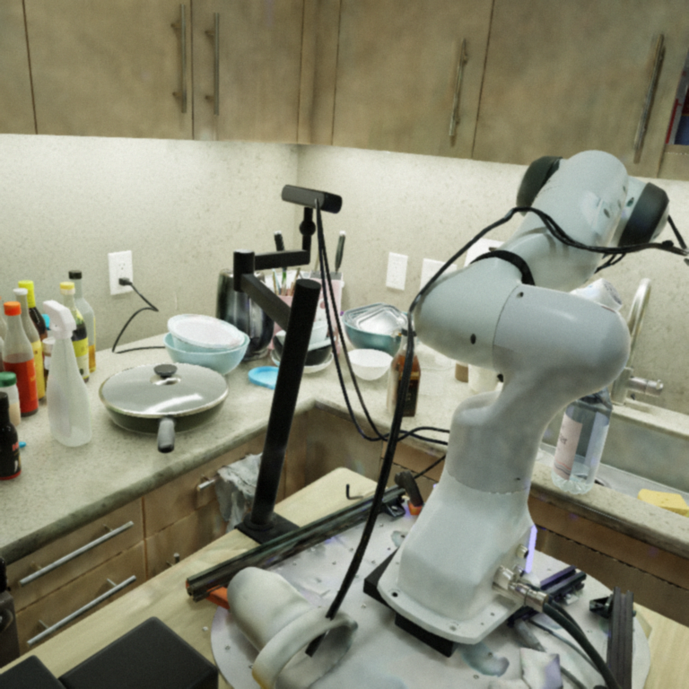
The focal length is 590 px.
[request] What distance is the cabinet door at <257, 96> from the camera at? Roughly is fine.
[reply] 58in
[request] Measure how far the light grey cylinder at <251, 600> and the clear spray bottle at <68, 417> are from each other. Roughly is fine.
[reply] 25in
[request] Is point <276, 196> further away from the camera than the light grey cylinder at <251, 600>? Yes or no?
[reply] Yes
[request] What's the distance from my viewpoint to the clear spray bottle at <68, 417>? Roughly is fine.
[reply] 45in
